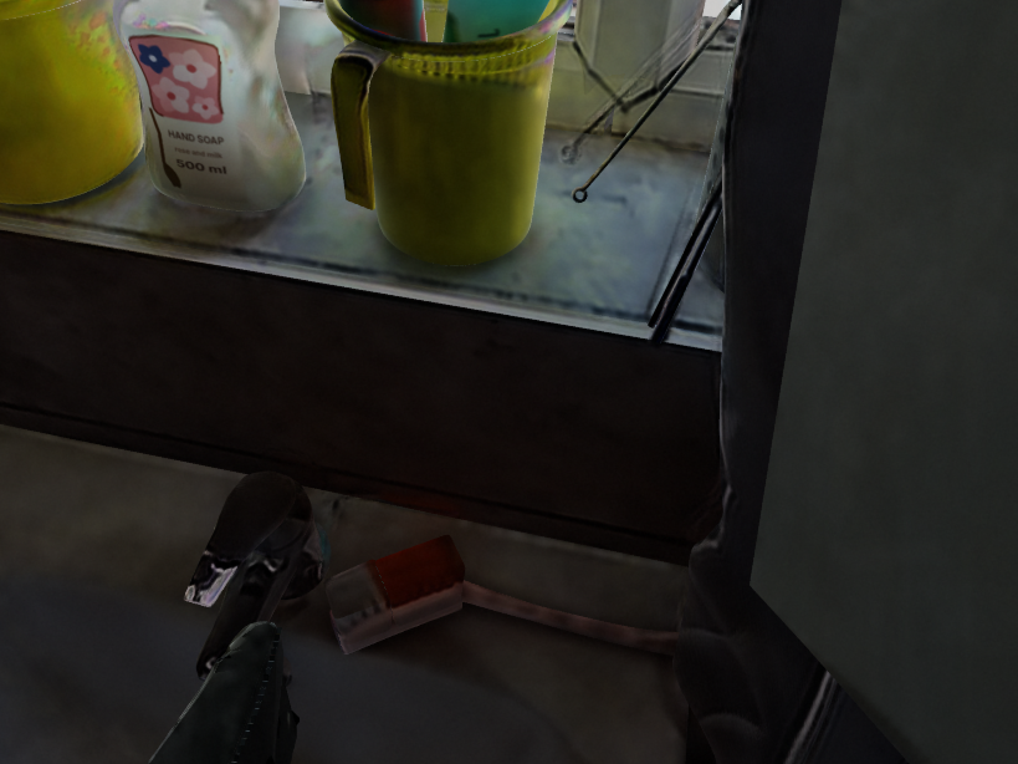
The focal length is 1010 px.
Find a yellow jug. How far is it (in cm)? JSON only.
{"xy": [9, 88], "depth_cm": 49.2}
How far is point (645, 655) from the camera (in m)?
0.553
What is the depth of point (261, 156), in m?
0.514
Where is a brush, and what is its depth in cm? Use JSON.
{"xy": [379, 604], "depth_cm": 53.7}
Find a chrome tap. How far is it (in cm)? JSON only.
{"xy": [285, 536], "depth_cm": 53.7}
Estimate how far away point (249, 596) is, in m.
0.526
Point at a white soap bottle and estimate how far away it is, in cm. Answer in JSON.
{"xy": [236, 127], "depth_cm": 50.0}
